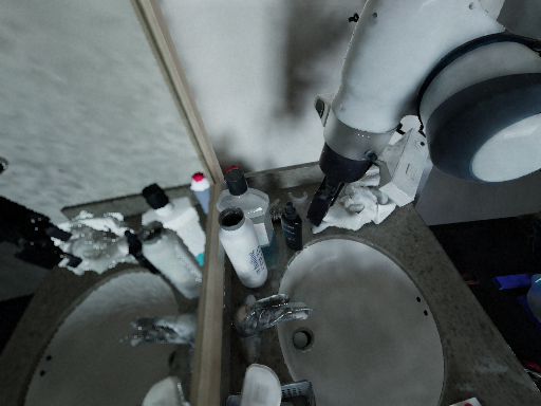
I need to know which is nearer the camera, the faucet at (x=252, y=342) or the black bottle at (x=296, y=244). faucet
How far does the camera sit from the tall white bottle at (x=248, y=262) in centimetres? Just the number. 52.2
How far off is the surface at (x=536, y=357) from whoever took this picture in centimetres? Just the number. 53.3
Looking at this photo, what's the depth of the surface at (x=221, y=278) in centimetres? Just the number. 54.7
